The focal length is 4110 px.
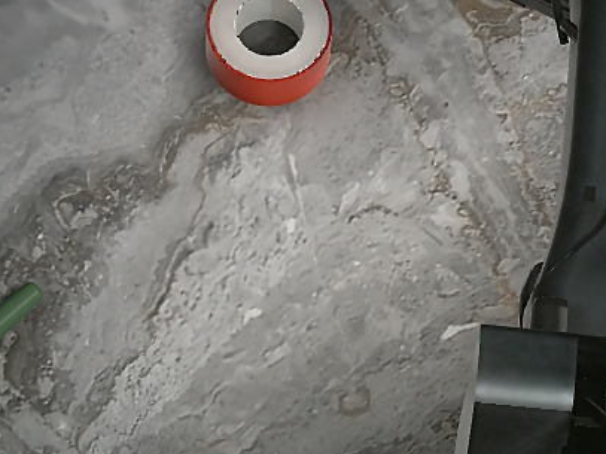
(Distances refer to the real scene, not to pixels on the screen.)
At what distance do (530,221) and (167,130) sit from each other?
0.149m

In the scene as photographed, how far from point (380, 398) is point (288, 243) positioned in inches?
2.91

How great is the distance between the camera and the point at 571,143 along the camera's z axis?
1251 mm

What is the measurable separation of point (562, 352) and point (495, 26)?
463 mm

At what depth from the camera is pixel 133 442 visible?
158.9 centimetres

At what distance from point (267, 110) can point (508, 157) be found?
3.86 inches

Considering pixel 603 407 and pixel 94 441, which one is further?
pixel 94 441

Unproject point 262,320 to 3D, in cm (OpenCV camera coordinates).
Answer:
(-1.6, 3.7, 160.9)

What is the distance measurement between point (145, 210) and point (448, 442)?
0.153 meters

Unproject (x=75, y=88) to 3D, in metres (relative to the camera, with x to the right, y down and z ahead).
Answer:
(-0.091, -0.055, 1.645)

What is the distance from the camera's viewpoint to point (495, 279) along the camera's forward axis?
63.74 inches

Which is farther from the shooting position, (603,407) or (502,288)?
(502,288)

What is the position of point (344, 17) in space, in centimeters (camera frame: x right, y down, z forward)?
(1.7, -8.5, 166.0)

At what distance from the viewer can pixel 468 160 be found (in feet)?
5.374

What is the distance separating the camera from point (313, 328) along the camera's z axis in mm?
1609

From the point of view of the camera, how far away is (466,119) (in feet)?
5.396

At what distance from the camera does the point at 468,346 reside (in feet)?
5.276

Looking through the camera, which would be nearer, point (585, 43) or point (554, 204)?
point (585, 43)

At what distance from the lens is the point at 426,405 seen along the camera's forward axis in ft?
5.243

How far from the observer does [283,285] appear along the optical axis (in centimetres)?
161.5

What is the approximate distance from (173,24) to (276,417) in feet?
0.567
